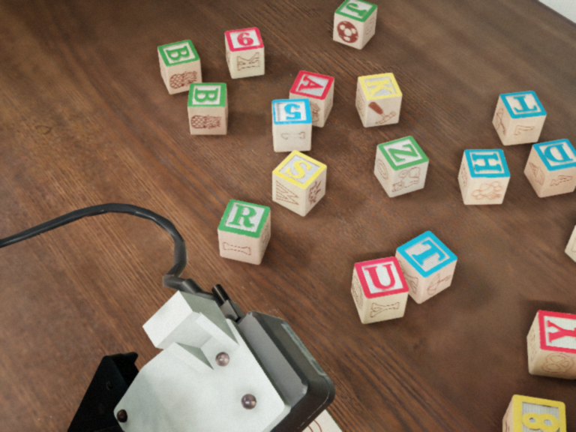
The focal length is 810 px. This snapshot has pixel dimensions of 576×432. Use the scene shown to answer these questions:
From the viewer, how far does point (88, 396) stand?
36.0 centimetres

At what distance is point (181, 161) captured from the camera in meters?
0.642

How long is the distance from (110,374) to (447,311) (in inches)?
10.78

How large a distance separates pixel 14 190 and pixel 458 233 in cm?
33.7

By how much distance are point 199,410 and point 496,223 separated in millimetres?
361

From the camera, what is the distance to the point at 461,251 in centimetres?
58.4

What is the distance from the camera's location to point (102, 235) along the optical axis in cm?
59.2

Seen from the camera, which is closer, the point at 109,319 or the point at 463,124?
the point at 109,319

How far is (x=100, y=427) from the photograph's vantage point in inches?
13.98

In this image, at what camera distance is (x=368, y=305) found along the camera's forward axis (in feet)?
1.724

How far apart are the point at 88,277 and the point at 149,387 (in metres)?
0.267

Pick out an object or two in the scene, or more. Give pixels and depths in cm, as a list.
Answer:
- wooden block (300,178): 58.9 cm
- letter block (556,163): 60.2 cm

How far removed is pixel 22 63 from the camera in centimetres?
72.2

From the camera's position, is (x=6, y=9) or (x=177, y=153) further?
(x=6, y=9)

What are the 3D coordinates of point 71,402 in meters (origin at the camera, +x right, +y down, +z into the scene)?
(-0.134, 0.116, 0.503)

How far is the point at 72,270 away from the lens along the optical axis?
1.872 feet

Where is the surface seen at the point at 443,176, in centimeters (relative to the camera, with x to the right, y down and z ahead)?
(12.1, -3.1, 63.3)

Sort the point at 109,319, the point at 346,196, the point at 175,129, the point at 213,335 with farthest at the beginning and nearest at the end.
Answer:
the point at 175,129, the point at 346,196, the point at 109,319, the point at 213,335
